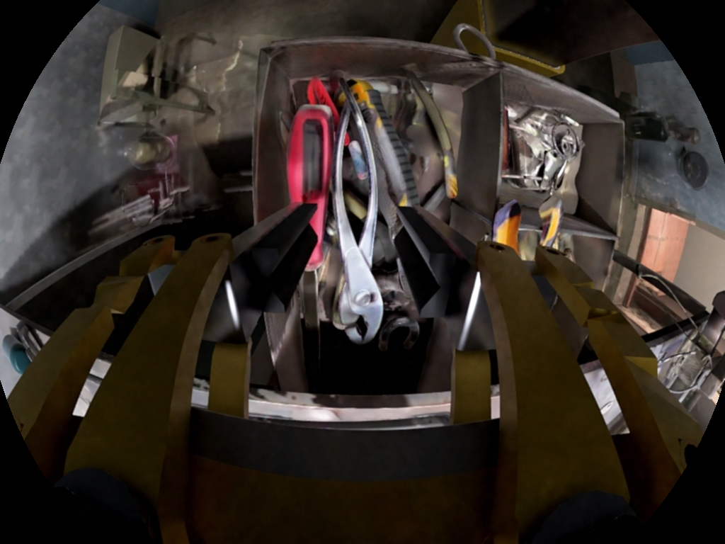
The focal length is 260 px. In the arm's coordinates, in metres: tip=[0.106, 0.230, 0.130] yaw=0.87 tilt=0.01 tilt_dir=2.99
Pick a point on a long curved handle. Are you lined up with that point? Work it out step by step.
Long curved handle: at (449, 161)
Going straight down, the gripper lands at: (358, 203)
Offset right in the picture ≈ 0.067 m
Offset up in the picture ≈ 0.037 m
Picture right, in the arm's axes = (cos(yaw), sin(yaw)) = (cos(0.87), sin(0.87)) = (0.645, 0.764)
Picture up, in the arm's axes = (-sin(yaw), cos(yaw)) = (-0.764, 0.645)
Move = offset right × picture right + offset up × picture up = 0.067 × (0.645, 0.764) + 0.037 × (-0.764, 0.645) = (0.015, 0.075) m
Goal = tip + move = (0.106, 0.230) + (0.015, 0.075) = (0.121, 0.305) m
Distance to move = √(0.015² + 0.075²) = 0.076 m
Lined up (within 0.02 m)? 0.076 ≥ 0.02, so no
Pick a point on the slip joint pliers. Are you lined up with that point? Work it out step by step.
Slip joint pliers: at (364, 302)
Going straight down, the gripper lands at: (358, 203)
Offset right in the picture ≈ 0.007 m
Offset up in the picture ≈ -0.074 m
Picture right, in the arm's axes = (cos(yaw), sin(yaw)) = (cos(0.87), sin(0.87)) = (0.645, 0.764)
Picture up, in the arm's axes = (-sin(yaw), cos(yaw)) = (-0.764, 0.645)
Move = offset right × picture right + offset up × picture up = 0.007 × (0.645, 0.764) + (-0.074) × (-0.764, 0.645) = (0.061, -0.042) m
Goal = tip + move = (0.106, 0.230) + (0.061, -0.042) = (0.167, 0.188) m
Distance to move = √(0.061² + (-0.042)²) = 0.074 m
Lined up (within 0.02 m)? 0.074 ≥ 0.02, so no
